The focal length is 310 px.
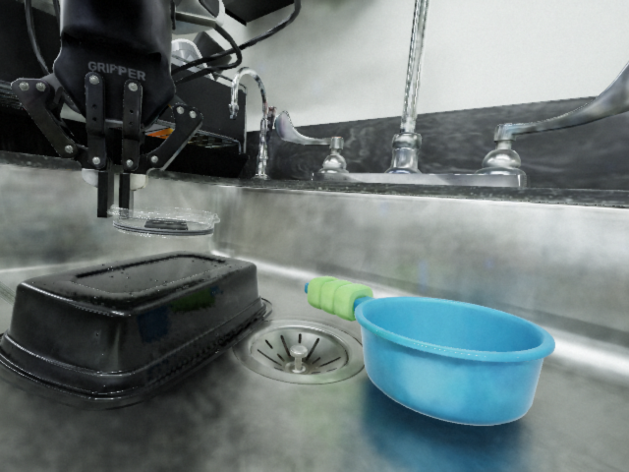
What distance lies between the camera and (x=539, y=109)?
37.0 centimetres

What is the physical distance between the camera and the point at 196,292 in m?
0.231

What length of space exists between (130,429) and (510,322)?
0.251 meters

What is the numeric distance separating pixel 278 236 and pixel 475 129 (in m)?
0.287

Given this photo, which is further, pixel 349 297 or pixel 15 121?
pixel 15 121

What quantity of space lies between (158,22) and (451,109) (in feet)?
1.205

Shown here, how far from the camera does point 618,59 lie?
0.348 metres

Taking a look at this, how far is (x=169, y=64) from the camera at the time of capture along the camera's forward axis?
0.241 m

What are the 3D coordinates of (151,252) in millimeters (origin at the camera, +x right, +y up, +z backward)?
(-228, -23, -418)

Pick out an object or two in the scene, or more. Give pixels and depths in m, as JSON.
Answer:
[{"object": "blue round container", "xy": [477, 386], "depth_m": 0.171}, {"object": "black plastic takeaway tray", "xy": [148, 328], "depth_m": 0.189}, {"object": "hot water lever", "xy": [287, 134], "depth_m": 0.480}, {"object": "clear round lid", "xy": [175, 217], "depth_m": 0.227}]

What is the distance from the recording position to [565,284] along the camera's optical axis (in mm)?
272

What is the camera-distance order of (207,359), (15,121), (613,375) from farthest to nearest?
1. (15,121)
2. (613,375)
3. (207,359)

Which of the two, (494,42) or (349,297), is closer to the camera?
(349,297)

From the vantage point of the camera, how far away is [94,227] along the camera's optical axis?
355 millimetres

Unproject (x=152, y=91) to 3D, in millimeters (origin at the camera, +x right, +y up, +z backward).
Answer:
(-128, 113, -236)

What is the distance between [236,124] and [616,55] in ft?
1.607

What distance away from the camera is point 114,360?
0.572 ft

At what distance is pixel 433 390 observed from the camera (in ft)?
0.581
